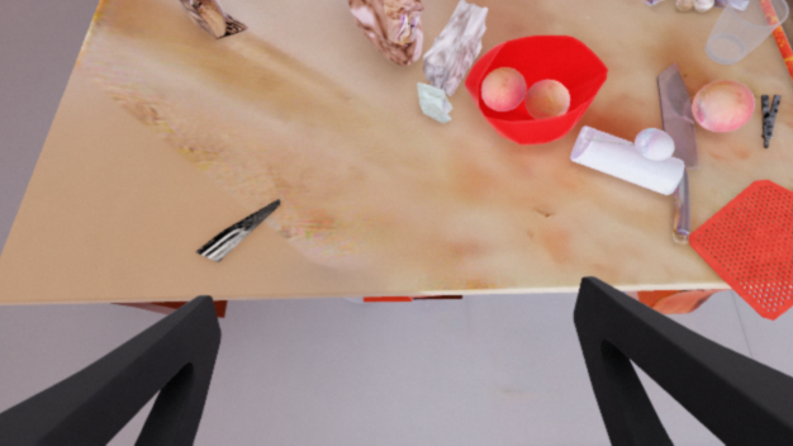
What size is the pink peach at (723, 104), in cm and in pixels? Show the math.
Physical size ≈ 7.1 cm
Opposite edges: (723, 80), (723, 131)
Apparent size = 131 − 80 = 51 px
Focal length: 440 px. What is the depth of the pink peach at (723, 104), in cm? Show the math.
Distance from the camera = focal length × physical size ÷ apparent size = 440 × 7.1 ÷ 51 = 61.3 cm
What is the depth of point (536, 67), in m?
0.696
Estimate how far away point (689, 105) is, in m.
0.673
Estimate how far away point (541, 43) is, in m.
0.661
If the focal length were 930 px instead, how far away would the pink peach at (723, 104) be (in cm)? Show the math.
Distance from the camera = focal length × physical size ÷ apparent size = 930 × 7.1 ÷ 51 = 129.5 cm
